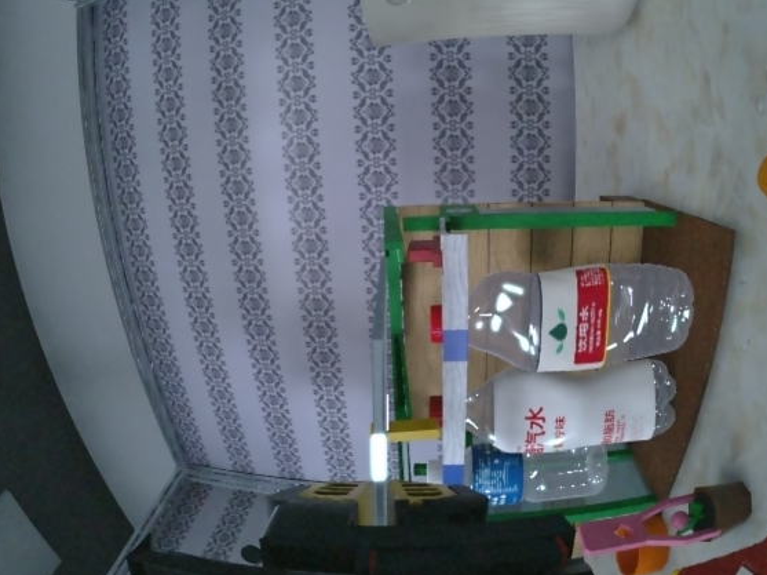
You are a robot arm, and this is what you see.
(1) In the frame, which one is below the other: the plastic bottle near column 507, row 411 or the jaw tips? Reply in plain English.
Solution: In the frame, the jaw tips are below the plastic bottle near column 507, row 411.
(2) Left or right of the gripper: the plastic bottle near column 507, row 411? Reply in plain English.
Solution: Right.
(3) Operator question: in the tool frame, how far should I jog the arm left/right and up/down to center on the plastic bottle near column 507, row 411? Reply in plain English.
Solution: Go 10.1 cm to the right and 2.9 cm down.
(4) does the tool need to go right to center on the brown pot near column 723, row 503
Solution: yep
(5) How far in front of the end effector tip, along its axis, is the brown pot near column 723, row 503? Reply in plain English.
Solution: Approx. 4.8 cm.
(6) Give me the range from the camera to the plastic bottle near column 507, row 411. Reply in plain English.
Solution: Maybe 33.8 cm.
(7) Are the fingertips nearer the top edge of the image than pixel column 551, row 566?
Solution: Yep.
